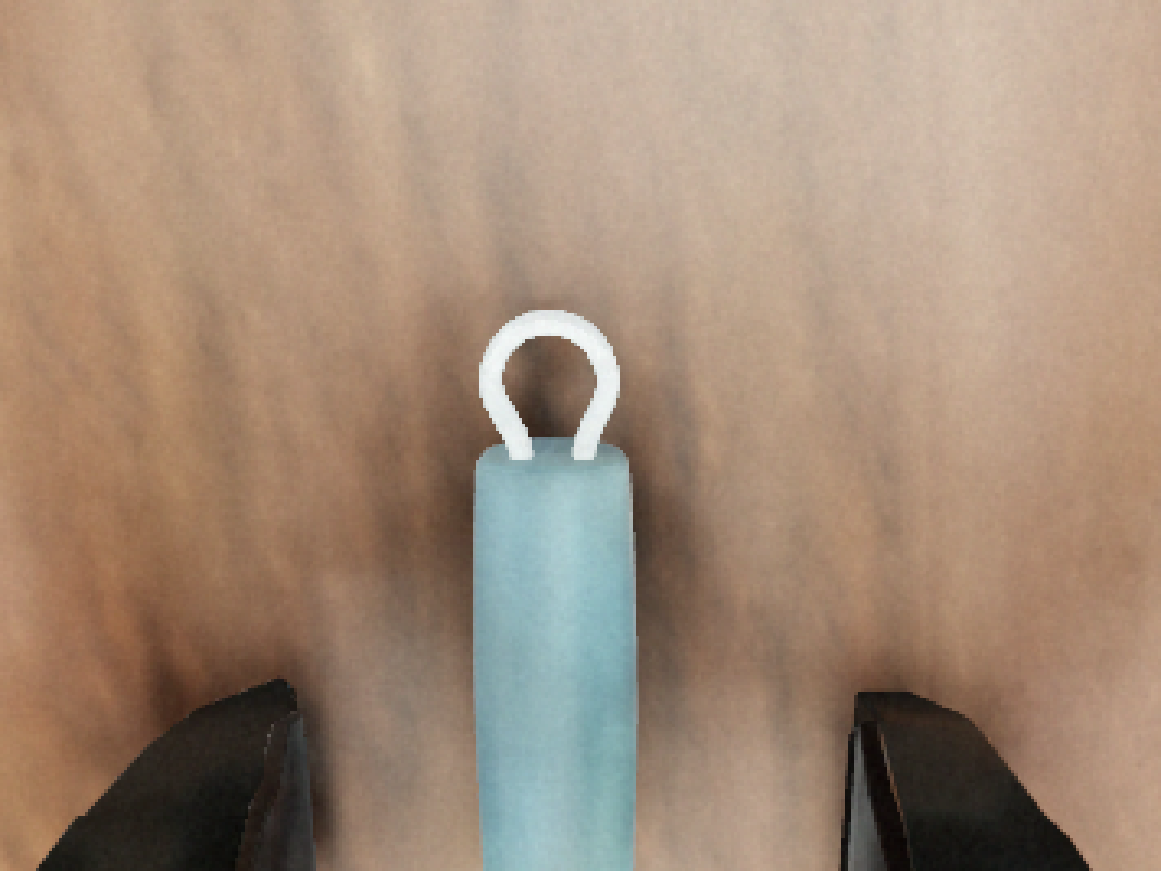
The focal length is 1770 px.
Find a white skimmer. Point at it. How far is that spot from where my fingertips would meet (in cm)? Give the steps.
Where the fingertips would meet: pixel (584, 793), depth ~ 16.9 cm
White skimmer: pixel (575, 530), depth ~ 14.3 cm
Ahead = object depth - fingertip depth = 14.3 - 16.9 = -2.6 cm
Right of the fingertips ~ 0.0 cm
Down from the fingertips ~ -2.5 cm
Distance = sqrt(ahead**2 + right**2 + down**2) = sqrt((-2.6)**2 + 0.0**2 + (-2.5)**2) = 3.6 cm
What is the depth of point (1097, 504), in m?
0.155
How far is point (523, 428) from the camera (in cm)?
14.6
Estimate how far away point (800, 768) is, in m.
0.169
